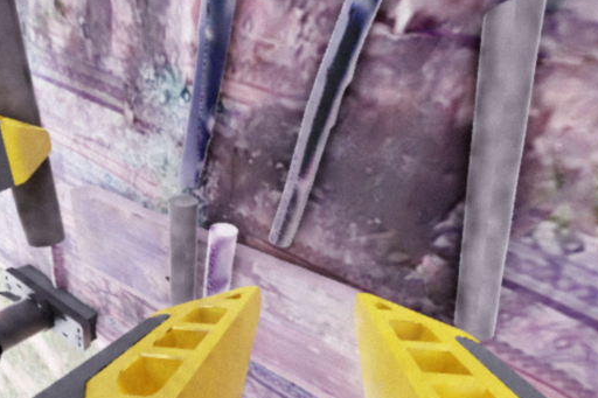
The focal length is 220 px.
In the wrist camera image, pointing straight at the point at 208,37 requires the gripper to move up.
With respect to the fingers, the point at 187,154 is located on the left.
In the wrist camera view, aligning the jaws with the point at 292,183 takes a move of 1.4 cm left and 2.3 cm up.
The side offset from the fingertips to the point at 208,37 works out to 7.6 cm left.
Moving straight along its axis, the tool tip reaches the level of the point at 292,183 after 9.0 cm.
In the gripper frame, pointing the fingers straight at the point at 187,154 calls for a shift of 10.9 cm left and 3.8 cm up.
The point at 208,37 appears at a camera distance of 15.7 cm.
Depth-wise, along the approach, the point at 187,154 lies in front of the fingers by 11.9 cm.
